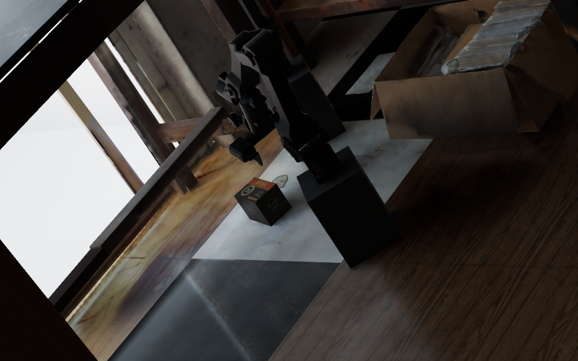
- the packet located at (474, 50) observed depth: 3.24 m
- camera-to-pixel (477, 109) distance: 3.20 m
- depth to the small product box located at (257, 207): 3.47 m
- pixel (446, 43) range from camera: 3.58 m
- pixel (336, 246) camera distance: 3.10 m
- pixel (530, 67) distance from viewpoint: 3.11 m
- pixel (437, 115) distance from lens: 3.29 m
